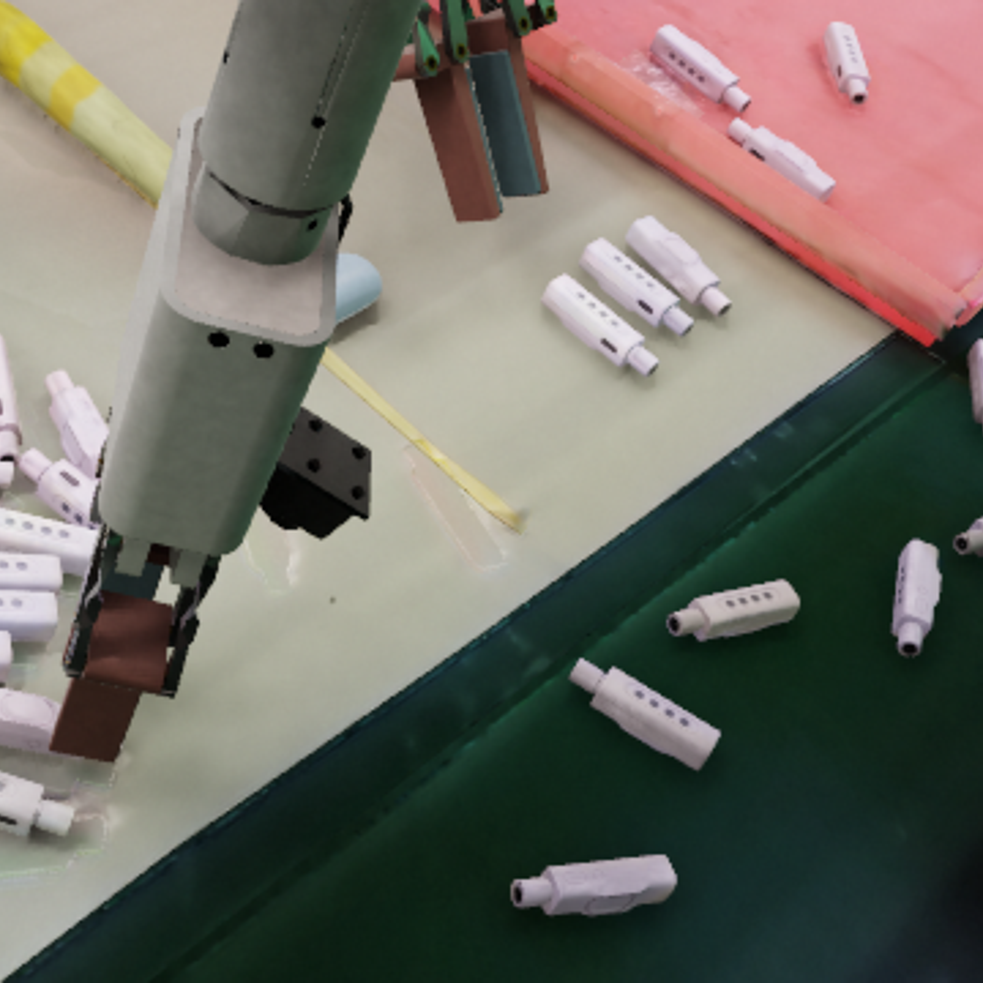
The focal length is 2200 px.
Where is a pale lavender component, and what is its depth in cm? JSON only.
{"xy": [689, 53], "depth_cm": 105.7}
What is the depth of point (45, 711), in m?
0.691
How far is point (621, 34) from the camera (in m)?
1.077
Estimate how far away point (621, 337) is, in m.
0.914
